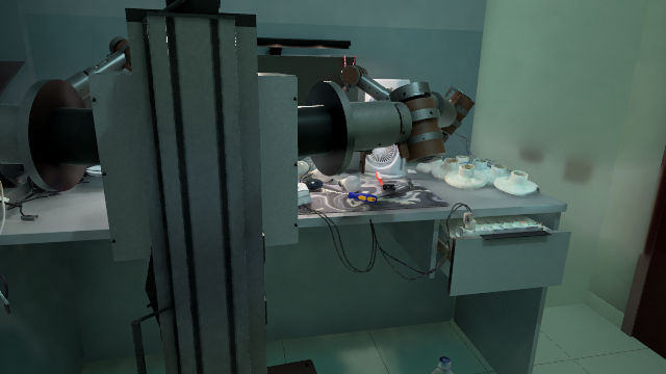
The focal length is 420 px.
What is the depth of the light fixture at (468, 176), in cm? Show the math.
Physical size ≈ 13.9 cm
Opposite edges: (444, 176), (486, 176)
Size in pixels = 486 - 444 = 42 px
Depth = focal length * physical size / size in pixels = 420 * 13.9 / 42 = 139.0 cm
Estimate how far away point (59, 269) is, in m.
1.449
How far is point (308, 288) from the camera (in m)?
1.748
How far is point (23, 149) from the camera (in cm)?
58.2
